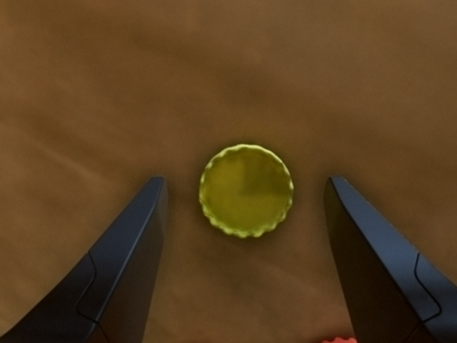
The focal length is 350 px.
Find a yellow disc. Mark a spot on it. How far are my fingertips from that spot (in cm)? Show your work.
Where the fingertips would meet: at (245, 187), depth ≈ 11.4 cm
Yellow disc: at (261, 194), depth ≈ 11.9 cm
Ahead = object depth − fingertip depth = 11.9 − 11.4 = 0.5 cm
Right of the fingertips ≈ 0.6 cm
Down from the fingertips ≈ 0.3 cm
Distance = √(ahead² + right² + down²) = √(0.5² + 0.6² + 0.3²) = 0.8 cm
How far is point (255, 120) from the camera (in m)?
0.119
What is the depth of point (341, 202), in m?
0.097
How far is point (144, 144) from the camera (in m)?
0.121
